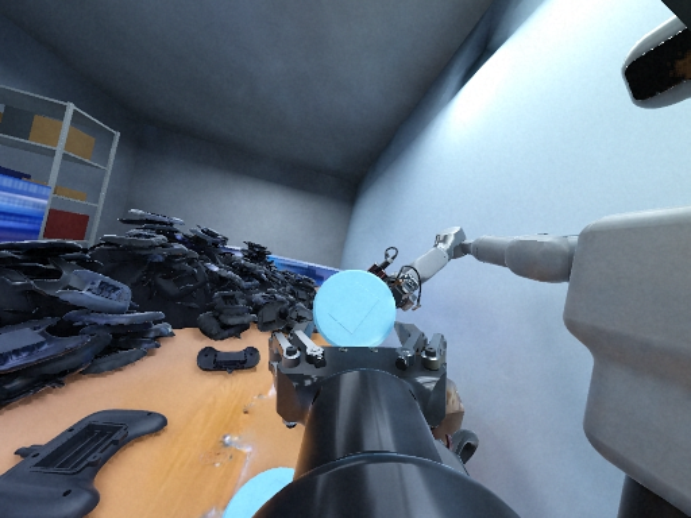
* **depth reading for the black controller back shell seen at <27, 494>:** 176 mm.
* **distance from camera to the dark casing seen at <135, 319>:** 374 mm.
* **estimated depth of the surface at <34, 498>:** 175 mm.
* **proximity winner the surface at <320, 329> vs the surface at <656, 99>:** The surface at <320, 329>.
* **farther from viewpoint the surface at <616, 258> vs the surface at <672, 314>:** The surface at <616, 258>.
